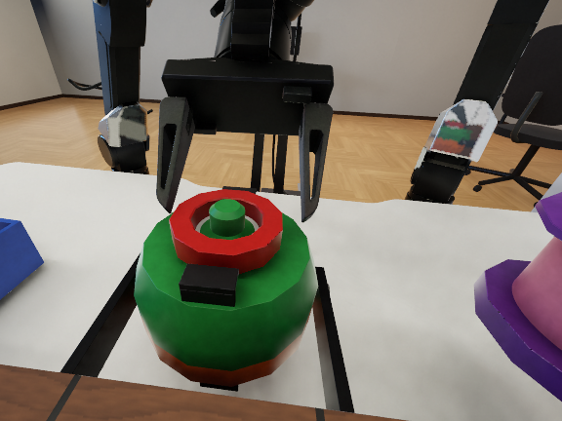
- Say the depth of the ring near x=260, y=207. [mm] Tell me briefly.
- Maybe 150 mm.
- As seen in the photo, which lies farther from the camera: the spot at x=307, y=361 or the spot at x=223, y=68? Tell me briefly.
- The spot at x=307, y=361 is the farther one.
- Judge whether the spot at x=110, y=339 lies more than 90 mm away from the camera. (yes/no)
- Yes
- Say the depth of the spot at x=8, y=402. [mm] Tell me briefly.
- Approximately 51 mm.
- Tell me the distance from the camera to the spot at x=436, y=142. [mm] Tell me briefly.
- Its depth is about 481 mm.
- Depth-wise, the spot at x=125, y=70 or the spot at x=180, y=346: which comes first? Tell me briefly.
- the spot at x=180, y=346
- How far is the spot at x=8, y=402 from the spot at x=436, y=142, in mm? Tell me briefly.
- Around 566 mm, point to point.
